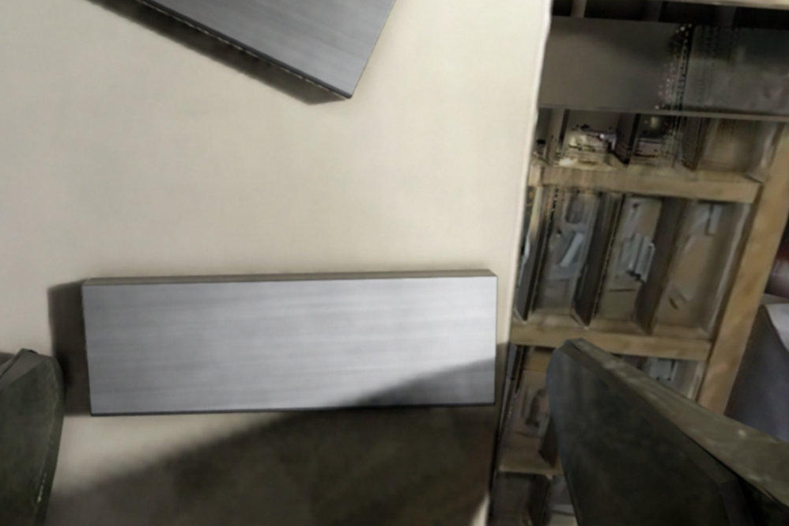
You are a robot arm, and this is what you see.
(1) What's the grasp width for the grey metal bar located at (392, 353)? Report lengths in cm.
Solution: Roughly 2.4 cm
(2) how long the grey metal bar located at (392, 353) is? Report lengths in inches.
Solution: Roughly 2.7 in
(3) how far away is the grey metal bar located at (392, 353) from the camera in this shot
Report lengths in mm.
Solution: Roughly 144 mm
